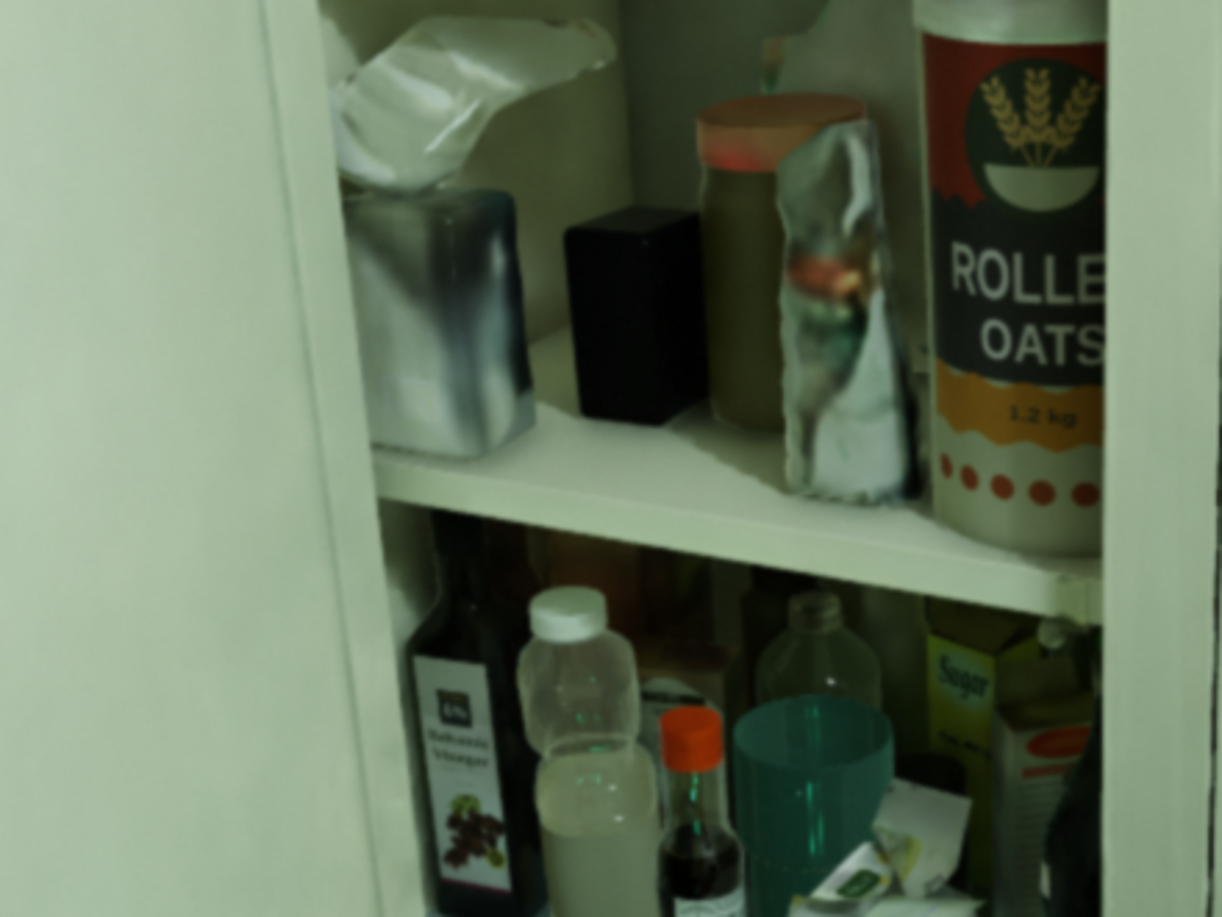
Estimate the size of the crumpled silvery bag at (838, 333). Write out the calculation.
Physical span ≈ 16.5 cm
Opposite edges: (810, 139), (862, 500)
Apparent span = sqrt((862 - 810)^2 + (500 - 139)^2) = 365 px
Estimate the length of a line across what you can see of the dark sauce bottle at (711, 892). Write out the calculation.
Physical span ≈ 4.4 cm
Opposite edges: (658, 896), (743, 890)
Apparent span = sqrt((743 - 658)^2 + (896 - 890)^2) = 85 px
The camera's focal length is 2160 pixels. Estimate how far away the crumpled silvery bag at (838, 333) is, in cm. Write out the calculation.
Distance from the camera = focal length * physical span / apparent span = 2160 * 16.5 / 365 = 97.6 cm
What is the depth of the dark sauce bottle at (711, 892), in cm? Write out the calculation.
Distance from the camera = focal length * physical span / apparent span = 2160 * 4.4 / 85 = 111.8 cm
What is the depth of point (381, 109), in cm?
106.4
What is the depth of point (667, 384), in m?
1.110
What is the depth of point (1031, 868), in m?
1.150
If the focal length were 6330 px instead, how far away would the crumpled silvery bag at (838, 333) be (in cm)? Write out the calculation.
Distance from the camera = focal length * physical span / apparent span = 6330 * 16.5 / 365 = 286.2 cm
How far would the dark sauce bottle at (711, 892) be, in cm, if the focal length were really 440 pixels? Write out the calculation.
Distance from the camera = focal length * physical span / apparent span = 440 * 4.4 / 85 = 22.8 cm
